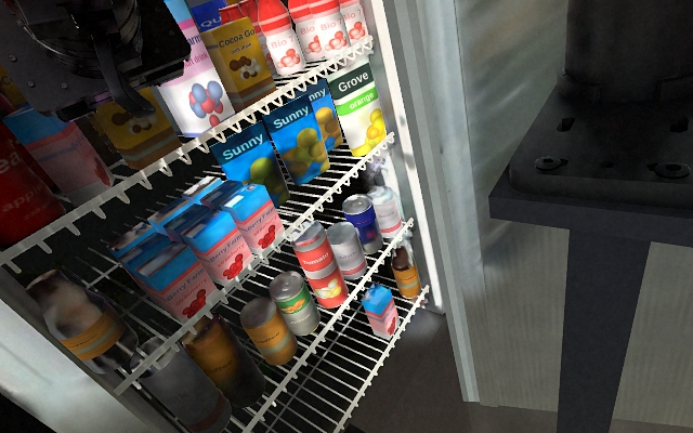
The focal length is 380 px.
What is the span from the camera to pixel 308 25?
1.698 feet

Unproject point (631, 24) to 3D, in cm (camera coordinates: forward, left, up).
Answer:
(16.0, -12.2, 8.2)

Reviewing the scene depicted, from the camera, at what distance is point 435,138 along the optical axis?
0.617 m

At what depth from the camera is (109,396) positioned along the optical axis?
31.0 centimetres

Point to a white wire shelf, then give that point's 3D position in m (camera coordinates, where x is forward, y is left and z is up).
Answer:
(275, 244), at (0.447, 0.084, -0.033)

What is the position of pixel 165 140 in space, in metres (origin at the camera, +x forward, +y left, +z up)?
(0.353, 0.171, 0.072)

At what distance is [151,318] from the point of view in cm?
70.9

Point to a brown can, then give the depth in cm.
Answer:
(236, 380), 45.9 cm

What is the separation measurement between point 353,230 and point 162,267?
30.4 centimetres

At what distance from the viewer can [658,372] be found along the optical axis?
80.3 centimetres

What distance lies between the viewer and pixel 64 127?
294 mm

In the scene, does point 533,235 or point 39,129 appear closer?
point 39,129

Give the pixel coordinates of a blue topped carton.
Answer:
(185, 273)

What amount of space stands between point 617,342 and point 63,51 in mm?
403

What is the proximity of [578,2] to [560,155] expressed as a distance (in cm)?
7.8

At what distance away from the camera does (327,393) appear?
801 millimetres

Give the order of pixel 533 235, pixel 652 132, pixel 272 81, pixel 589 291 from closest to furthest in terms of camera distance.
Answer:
1. pixel 652 132
2. pixel 589 291
3. pixel 272 81
4. pixel 533 235

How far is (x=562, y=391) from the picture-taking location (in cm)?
34.9

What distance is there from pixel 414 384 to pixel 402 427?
86 millimetres

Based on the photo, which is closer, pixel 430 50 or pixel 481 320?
pixel 430 50
